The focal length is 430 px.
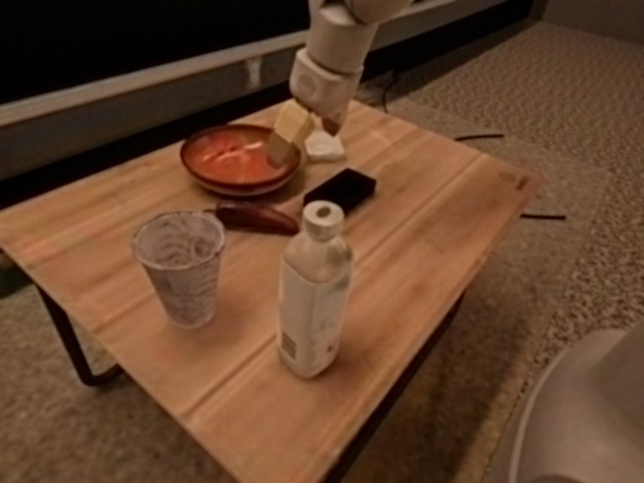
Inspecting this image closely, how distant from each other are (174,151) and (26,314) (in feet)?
2.001

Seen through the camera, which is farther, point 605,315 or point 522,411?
point 605,315

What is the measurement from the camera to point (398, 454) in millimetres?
881

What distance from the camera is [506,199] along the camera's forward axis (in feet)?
2.635

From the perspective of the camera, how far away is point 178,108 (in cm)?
122.0

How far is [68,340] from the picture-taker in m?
0.770

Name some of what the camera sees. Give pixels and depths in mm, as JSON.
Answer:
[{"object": "cup", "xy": [175, 277], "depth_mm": 440}, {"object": "white bottle", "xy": [314, 319], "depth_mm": 409}, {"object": "dark red pepper", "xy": [241, 214], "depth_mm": 647}]

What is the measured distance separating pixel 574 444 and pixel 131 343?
2.130 feet

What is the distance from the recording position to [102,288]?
1.819ft

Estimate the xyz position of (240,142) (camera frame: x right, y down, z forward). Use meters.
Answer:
(-0.159, -0.191, 0.834)

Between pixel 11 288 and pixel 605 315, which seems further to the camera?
pixel 605 315

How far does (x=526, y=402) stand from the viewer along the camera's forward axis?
0.828 metres

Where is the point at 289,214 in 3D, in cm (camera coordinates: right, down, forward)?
(-5.3, -4.5, 70.9)

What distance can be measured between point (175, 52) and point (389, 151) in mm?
846

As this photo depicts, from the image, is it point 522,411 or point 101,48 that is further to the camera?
point 101,48

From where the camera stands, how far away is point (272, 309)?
0.554m

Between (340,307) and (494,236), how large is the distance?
15.77 inches

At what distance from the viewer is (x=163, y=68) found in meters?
1.209
